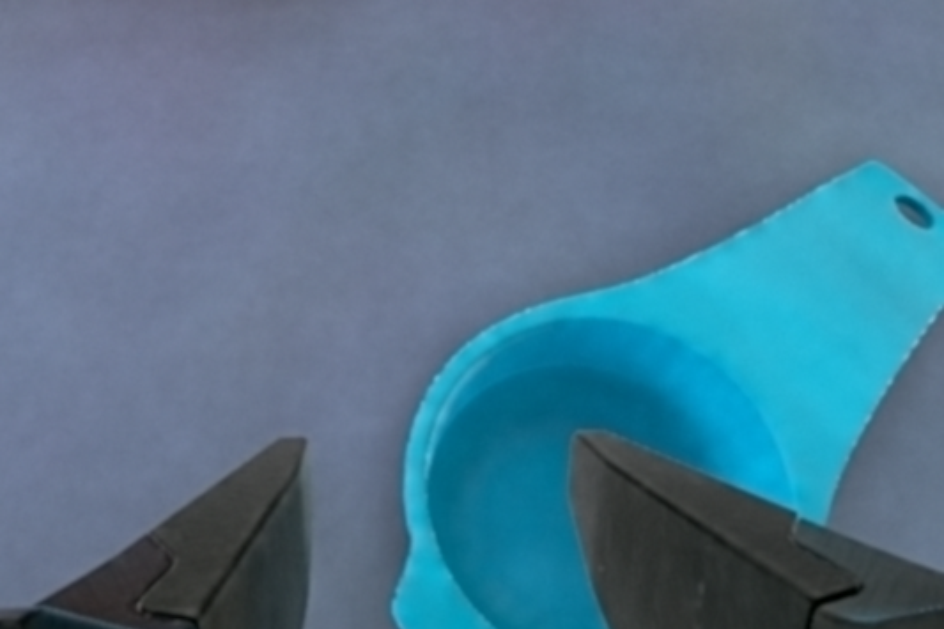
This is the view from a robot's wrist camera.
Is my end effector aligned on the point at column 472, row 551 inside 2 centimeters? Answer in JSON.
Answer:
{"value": false}
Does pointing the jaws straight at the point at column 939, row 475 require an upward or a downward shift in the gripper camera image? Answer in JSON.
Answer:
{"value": "down"}
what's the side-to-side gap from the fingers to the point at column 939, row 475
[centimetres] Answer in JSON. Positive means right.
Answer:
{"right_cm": 10.7}
